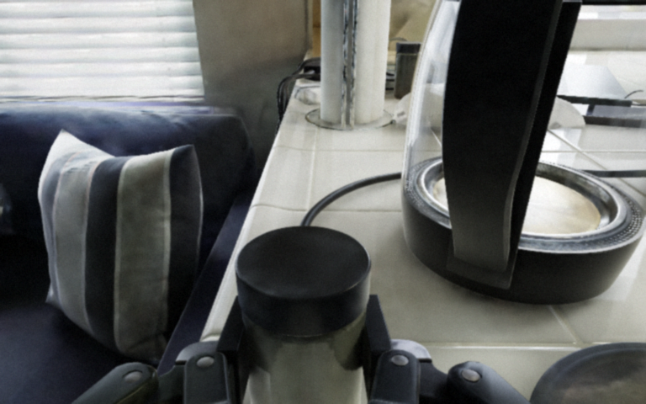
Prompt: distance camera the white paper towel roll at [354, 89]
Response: 55cm from the camera.

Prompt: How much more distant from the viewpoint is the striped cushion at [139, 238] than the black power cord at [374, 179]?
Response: 39cm, approximately.

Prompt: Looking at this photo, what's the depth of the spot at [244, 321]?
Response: It's roughly 14cm from the lens.

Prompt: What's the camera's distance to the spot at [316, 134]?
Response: 56cm.

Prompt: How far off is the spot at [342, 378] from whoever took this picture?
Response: 14cm.

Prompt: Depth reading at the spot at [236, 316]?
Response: Its depth is about 15cm.

